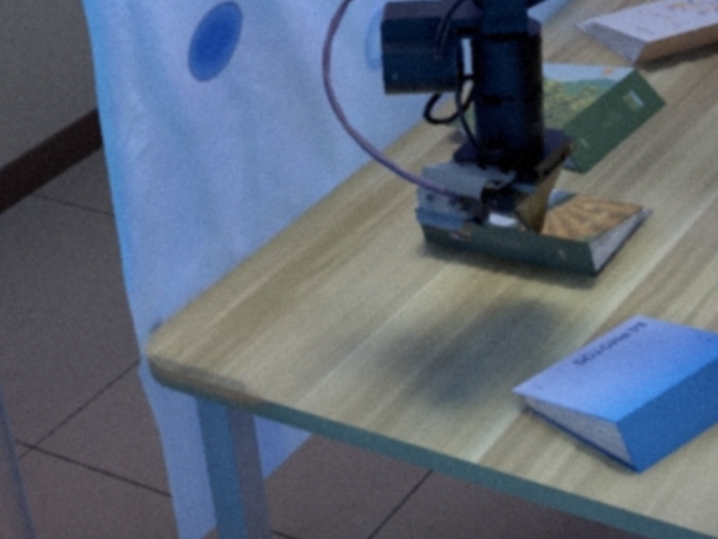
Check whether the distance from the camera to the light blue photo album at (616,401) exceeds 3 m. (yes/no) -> No.
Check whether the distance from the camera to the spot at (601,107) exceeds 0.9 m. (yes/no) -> Yes.
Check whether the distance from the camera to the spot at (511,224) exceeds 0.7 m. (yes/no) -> Yes.
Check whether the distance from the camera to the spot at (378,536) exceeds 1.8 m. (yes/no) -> Yes.
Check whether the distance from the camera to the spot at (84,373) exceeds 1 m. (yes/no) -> Yes.
